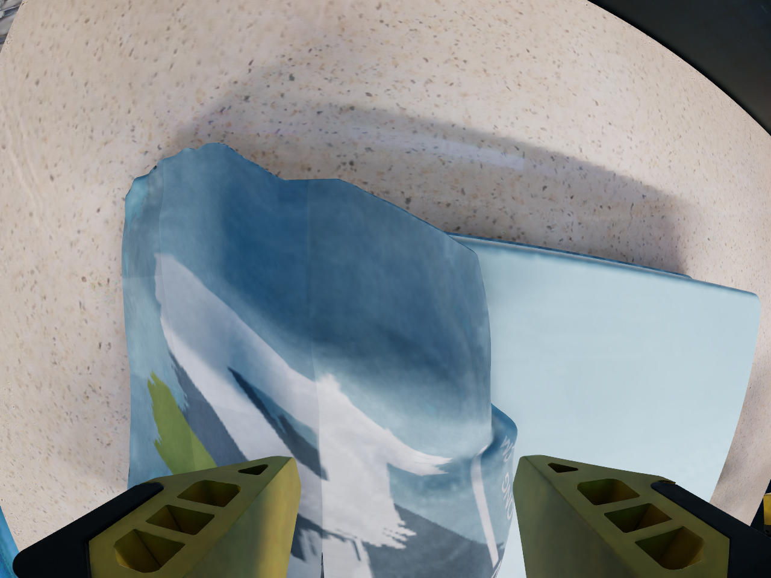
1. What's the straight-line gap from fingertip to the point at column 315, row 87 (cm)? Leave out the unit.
19.3
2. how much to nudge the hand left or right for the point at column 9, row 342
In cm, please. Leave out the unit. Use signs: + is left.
24.9
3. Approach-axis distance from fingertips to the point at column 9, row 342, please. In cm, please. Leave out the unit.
6.0
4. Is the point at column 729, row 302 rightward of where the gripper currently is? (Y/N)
Y
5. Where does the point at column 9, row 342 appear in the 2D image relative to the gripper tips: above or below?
above
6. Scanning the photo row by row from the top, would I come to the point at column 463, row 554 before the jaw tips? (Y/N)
N
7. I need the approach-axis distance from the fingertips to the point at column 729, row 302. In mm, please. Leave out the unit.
94
